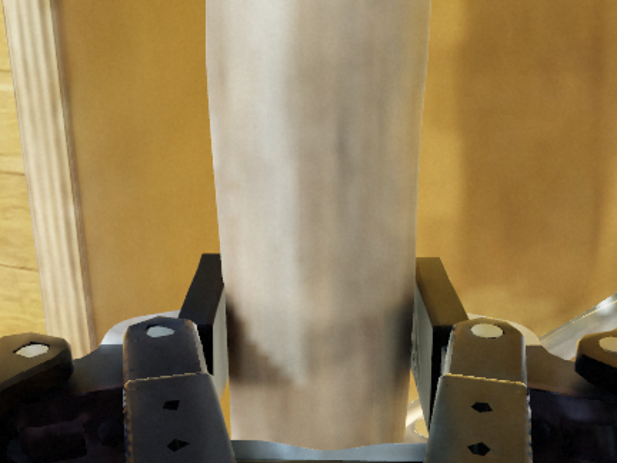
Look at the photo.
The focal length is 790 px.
* **pixel [30, 393] z-depth:** 11.4 cm
* **pixel [423, 425] z-depth:** 25.6 cm
* **pixel [412, 280] z-depth:** 15.2 cm
* **pixel [276, 46] z-depth:** 12.5 cm
* **pixel [410, 112] z-depth:** 13.8 cm
